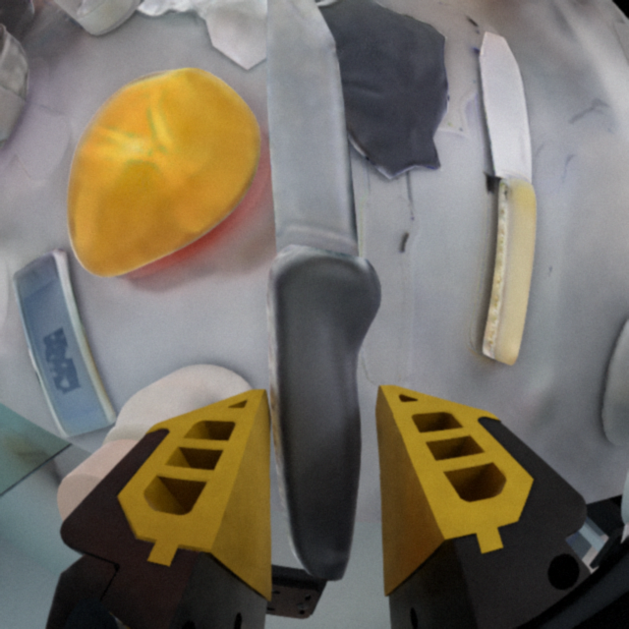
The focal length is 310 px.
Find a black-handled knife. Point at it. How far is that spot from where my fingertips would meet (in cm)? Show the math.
Where the fingertips would meet: at (322, 397), depth ≈ 9.5 cm
Black-handled knife: at (309, 430), depth ≈ 9.0 cm
Ahead = object depth - fingertip depth = 9.0 - 9.5 = -0.5 cm
Right of the fingertips ≈ -0.4 cm
Down from the fingertips ≈ 1.0 cm
Total distance = √(ahead² + right² + down²) = √((-0.5)² + (-0.4)² + 1.0²) = 1.2 cm
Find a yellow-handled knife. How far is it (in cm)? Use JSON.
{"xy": [518, 156], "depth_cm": 18.2}
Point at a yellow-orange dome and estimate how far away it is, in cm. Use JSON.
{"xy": [208, 154], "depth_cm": 15.1}
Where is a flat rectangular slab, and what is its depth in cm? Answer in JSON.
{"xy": [85, 399], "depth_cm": 20.5}
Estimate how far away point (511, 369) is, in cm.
21.0
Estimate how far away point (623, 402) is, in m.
0.20
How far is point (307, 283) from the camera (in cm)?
8.4
